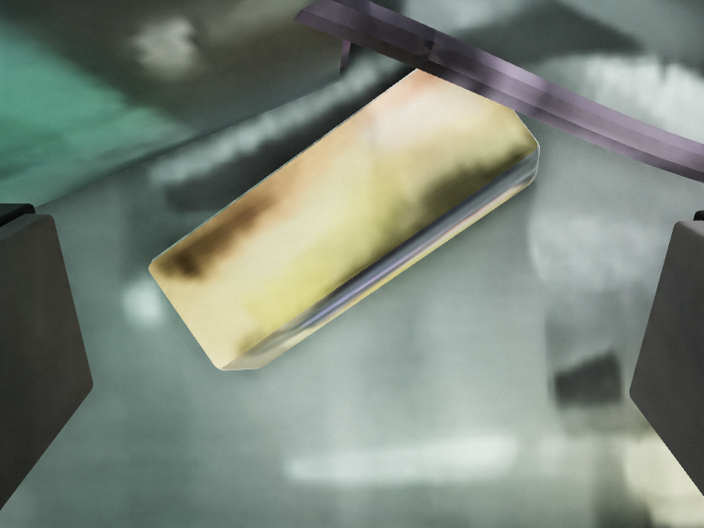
Input: camera to the point at (630, 42) distance pls
Give it in centimeters. A rough figure will do.
Output: 10 cm.
Input: please estimate depth for the yellow sponge at (342, 247)
Give it in centimeters. A rough figure will do.
Output: 8 cm.
Input: the depth at the point at (700, 180)? Give it in centimeters. A rough figure will do.
Output: 8 cm.
Input: In this image, is the point at (568, 432) over 21 cm away from the camera?
Output: Nope.
Input: How far are the yellow sponge at (342, 247) and the point at (630, 42) from each other? Give it in centimeters. A rough figure will do.
Output: 7 cm.
Input: How far is the point at (341, 310) from me, looking through this camera? Give it in centimeters. A rough figure will do.
Output: 10 cm.
